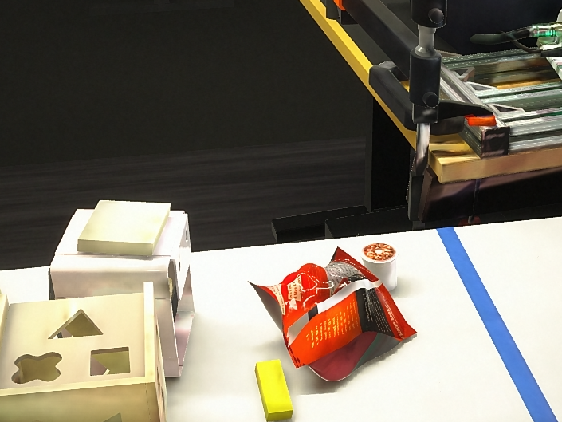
Prompt: Check: the red snack bag at x=328, y=332 nearer than 200 centimetres to camera? Format: JSON
Response: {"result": true}

Prompt: Check: the spot at x=485, y=416 nearer than 50 centimetres to camera? Format: JSON
Response: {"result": false}

Prompt: Check: the spot at x=505, y=419 nearer than 200 centimetres to camera? Format: JSON
Response: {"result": true}

